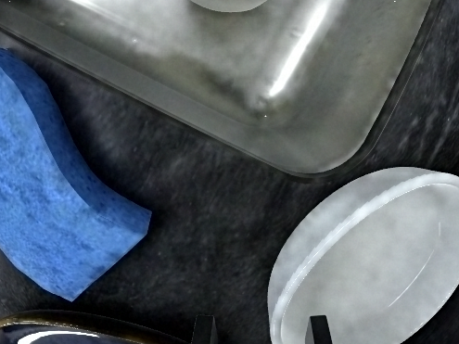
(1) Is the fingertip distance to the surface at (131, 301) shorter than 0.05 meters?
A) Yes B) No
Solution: B)
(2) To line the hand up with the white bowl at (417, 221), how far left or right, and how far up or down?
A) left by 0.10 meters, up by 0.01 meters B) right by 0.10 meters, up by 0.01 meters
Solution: B)
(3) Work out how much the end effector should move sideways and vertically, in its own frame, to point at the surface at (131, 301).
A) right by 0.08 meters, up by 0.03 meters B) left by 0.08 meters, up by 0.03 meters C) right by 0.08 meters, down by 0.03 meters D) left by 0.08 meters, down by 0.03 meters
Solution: D)
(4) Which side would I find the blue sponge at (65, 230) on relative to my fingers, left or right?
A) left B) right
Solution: A)
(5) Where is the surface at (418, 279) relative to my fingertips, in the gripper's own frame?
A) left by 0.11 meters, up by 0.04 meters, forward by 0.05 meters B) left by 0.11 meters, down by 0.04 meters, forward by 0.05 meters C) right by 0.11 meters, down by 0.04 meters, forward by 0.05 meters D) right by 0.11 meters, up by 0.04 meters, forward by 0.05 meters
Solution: C)
